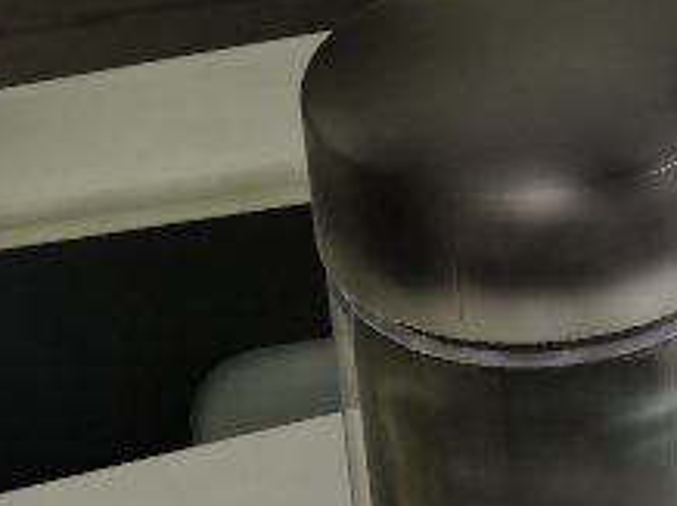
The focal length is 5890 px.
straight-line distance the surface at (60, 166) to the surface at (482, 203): 193 mm
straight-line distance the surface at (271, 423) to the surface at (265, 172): 34 mm
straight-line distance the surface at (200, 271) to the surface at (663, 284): 184 mm
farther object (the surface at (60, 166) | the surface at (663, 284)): the surface at (60, 166)
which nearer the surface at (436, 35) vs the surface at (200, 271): the surface at (436, 35)
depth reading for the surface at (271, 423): 730 mm
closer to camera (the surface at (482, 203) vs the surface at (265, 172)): the surface at (482, 203)
